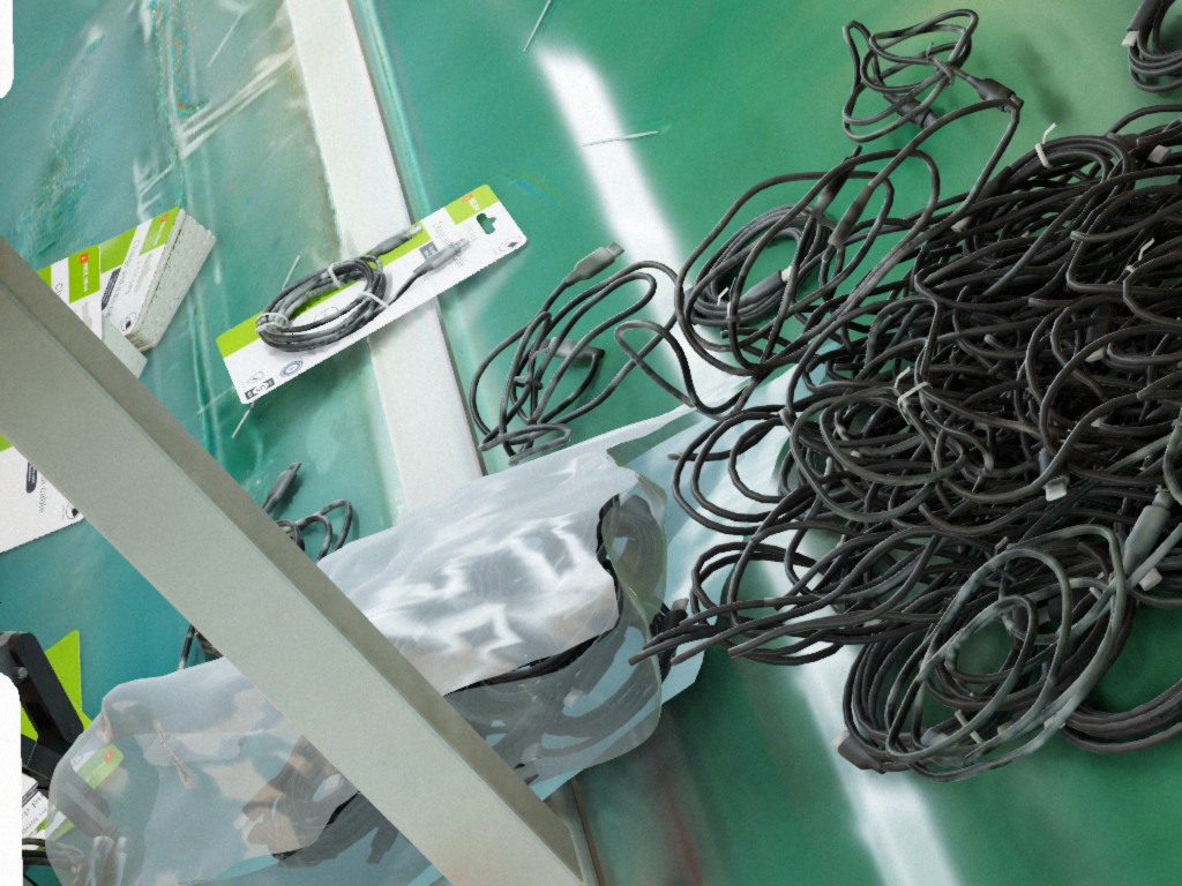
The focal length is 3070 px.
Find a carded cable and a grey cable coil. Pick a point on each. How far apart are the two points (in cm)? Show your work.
Carded cable: at (352, 302), depth ≈ 169.0 cm
Grey cable coil: at (1136, 548), depth ≈ 109.5 cm
Gap across the image ≈ 34.5 cm
Depth gap = 169.0 - 109.5 = 59.5 cm
Straight-line distance = √(gap across the image² + depth gap²) = √(34.5² + 59.5²) = 68.8 cm
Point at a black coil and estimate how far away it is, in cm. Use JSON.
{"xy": [830, 192], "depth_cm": 130.8}
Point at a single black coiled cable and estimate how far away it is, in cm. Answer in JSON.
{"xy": [1145, 67], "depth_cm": 138.7}
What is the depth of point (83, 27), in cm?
243.7
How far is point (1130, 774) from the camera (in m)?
1.087
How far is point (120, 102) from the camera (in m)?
2.254
